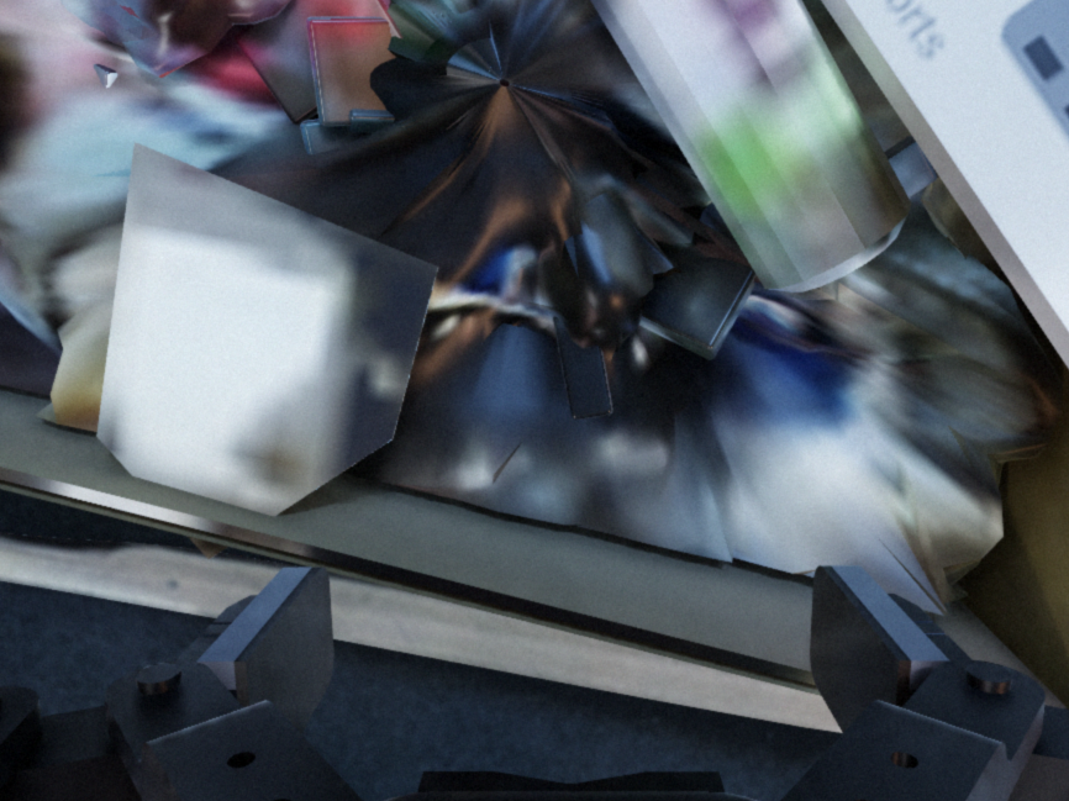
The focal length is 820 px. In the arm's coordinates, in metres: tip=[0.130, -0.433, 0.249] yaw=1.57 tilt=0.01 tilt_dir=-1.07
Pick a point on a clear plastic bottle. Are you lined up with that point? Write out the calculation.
Clear plastic bottle: at (794, 222)
Where the gripper would land: (573, 425)
Offset right in the picture ~ 0.069 m
Offset up in the picture ~ 0.072 m
Picture right, in the arm's axes = (cos(yaw), sin(yaw)) = (cos(1.57), sin(1.57)) = (0.001, 1.000)
Picture up, in the arm's axes = (-sin(yaw), cos(yaw)) = (-1.000, 0.001)
Move = offset right * picture right + offset up * picture up = 0.069 * (0.001, 1.000) + 0.072 * (-1.000, 0.001) = (-0.072, 0.069) m
Goal = tip + move = (0.130, -0.433) + (-0.072, 0.069) = (0.058, -0.364) m
Distance to move = sqrt((-0.072)**2 + 0.069**2) = 0.100 m
Lined up (within 0.02 m)? 0.100 >= 0.02, so no
